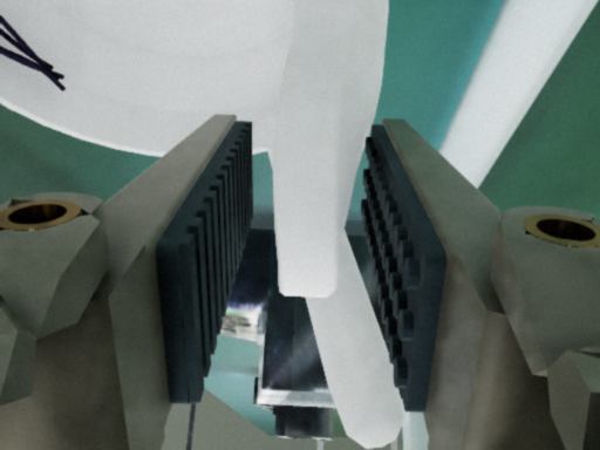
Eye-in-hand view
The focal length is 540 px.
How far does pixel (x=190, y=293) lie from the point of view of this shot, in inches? Pixel (x=190, y=293) appears at a camera distance of 2.1 inches.
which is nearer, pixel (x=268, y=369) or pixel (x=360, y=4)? Comparing pixel (x=268, y=369) with pixel (x=360, y=4), the nearer to the camera is pixel (x=360, y=4).
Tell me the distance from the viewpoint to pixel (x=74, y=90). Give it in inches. The estimated depth of pixel (x=74, y=90) from the camera is 5.7 inches.
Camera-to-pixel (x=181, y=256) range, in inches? The picture puts pixel (x=181, y=256) at a depth of 2.0 inches.
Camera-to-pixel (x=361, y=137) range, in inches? The depth of pixel (x=361, y=137) is 3.4 inches.
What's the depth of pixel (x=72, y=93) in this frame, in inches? In camera coordinates, pixel (x=72, y=93) has a depth of 5.6 inches.
